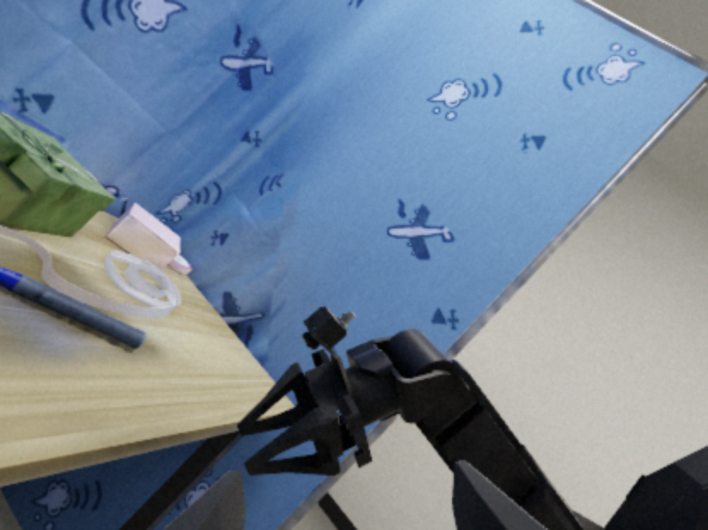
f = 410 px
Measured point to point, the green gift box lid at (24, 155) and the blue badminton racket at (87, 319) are 25 cm apart.
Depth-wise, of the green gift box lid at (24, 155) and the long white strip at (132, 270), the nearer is the green gift box lid.
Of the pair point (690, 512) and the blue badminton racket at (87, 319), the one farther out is the blue badminton racket at (87, 319).
